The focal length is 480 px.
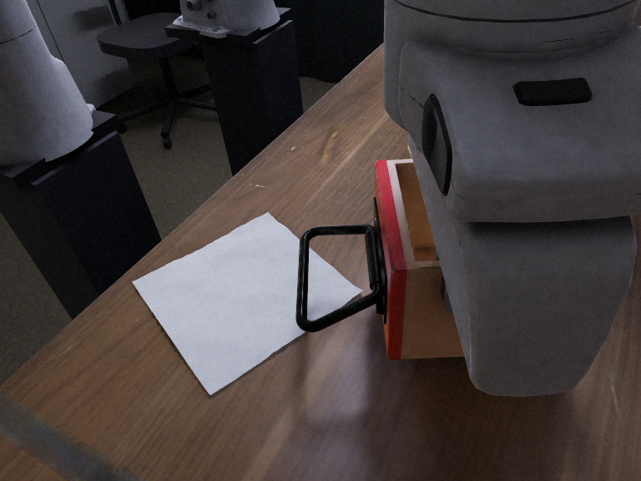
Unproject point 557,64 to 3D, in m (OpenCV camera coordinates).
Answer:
(0.073, -0.054, 0.147)

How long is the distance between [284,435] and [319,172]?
318mm

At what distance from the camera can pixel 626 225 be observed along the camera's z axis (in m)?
0.14

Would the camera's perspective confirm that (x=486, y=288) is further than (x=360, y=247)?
No

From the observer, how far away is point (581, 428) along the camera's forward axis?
309 mm

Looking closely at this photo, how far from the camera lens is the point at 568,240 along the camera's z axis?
14.4 cm

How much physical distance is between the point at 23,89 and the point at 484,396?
59.3cm

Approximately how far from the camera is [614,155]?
0.13 meters

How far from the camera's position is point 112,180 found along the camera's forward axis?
69.2 centimetres

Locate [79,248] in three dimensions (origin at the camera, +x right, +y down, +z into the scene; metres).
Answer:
(-0.339, 0.011, 0.672)

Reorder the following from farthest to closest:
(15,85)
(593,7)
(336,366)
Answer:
(15,85) > (336,366) > (593,7)

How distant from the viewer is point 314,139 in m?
0.62

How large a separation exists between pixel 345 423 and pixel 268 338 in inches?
3.68

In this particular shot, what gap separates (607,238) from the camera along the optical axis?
144mm

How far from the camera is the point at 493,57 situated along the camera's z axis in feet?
0.49

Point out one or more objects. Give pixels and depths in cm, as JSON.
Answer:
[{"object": "wooden drawer", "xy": [400, 198], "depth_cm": 31.8}, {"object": "white paper towel", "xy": [249, 320], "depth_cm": 39.7}]

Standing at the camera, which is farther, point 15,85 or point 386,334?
point 15,85

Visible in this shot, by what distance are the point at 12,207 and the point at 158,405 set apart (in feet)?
1.58
